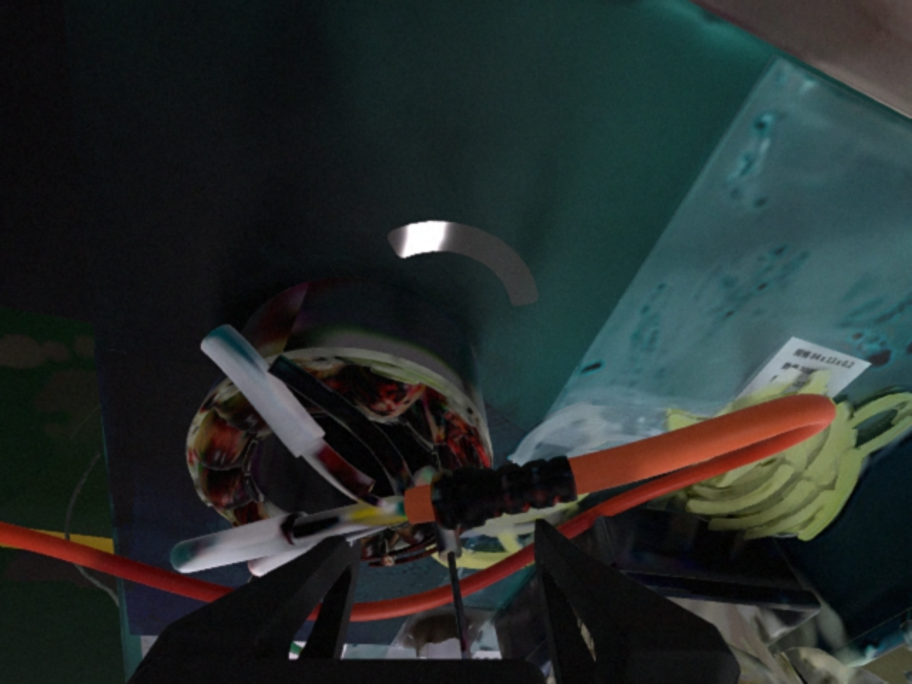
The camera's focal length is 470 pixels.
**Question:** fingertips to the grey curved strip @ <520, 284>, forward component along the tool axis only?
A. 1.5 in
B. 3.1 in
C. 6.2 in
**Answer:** B

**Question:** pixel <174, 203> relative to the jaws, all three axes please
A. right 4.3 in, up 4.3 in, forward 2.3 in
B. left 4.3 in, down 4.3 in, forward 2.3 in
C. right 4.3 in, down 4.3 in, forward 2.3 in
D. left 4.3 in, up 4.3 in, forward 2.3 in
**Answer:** D

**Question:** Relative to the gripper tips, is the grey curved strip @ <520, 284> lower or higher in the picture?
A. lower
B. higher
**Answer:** B

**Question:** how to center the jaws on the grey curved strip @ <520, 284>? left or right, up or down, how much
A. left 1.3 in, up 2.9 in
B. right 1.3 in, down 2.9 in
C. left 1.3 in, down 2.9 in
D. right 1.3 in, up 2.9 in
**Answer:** D

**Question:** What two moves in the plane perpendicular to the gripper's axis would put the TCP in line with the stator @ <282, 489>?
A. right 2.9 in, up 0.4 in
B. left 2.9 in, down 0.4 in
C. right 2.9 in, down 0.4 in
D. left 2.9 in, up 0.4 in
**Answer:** B

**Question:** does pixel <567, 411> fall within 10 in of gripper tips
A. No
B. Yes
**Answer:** B

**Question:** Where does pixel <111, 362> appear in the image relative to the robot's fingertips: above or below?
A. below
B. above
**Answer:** B

